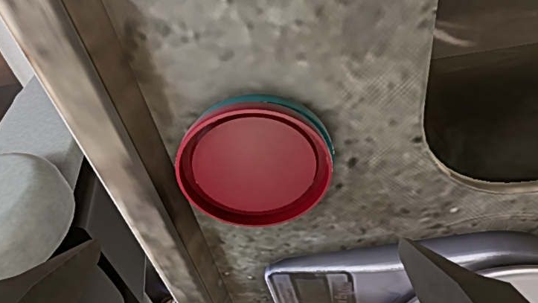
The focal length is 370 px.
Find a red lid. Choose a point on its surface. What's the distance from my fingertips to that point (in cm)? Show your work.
Where the fingertips would meet: at (250, 231), depth: about 12.8 cm
Red lid: at (232, 183), depth: about 20.4 cm
Ahead = object depth - fingertip depth = 20.4 - 12.8 = 7.6 cm
Right of the fingertips: about -1.2 cm
Down from the fingertips: about -1.3 cm
Straight-line distance = sqrt(ahead^2 + right^2 + down^2) = sqrt(7.6^2 + (-1.2)^2 + (-1.3)^2) = 7.8 cm
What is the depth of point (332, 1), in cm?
15.3
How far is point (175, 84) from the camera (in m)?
0.18
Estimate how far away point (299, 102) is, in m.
0.18
